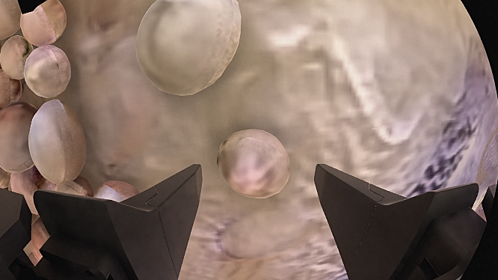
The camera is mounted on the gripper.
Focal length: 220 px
Operator: How should I move — left/right, up/down — so the gripper aims at the spot at (18, 87)?
Robot: left: 6.8 inches, then up: 2.3 inches
Operator: Please estimate how far the spot at (18, 87) lies ahead of the gripper tips along its pointing axis.
Robot: approx. 0.2 inches
